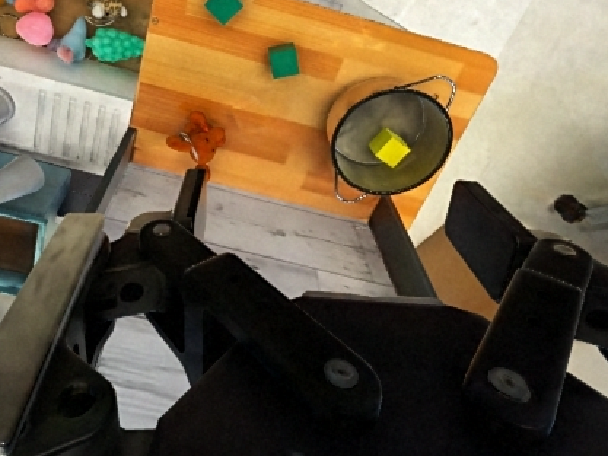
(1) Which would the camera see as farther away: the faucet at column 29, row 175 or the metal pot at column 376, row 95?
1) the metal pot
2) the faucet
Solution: 1
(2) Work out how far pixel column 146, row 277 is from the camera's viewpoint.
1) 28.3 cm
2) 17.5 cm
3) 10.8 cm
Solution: 3
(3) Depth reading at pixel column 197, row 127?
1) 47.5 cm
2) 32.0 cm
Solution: 1
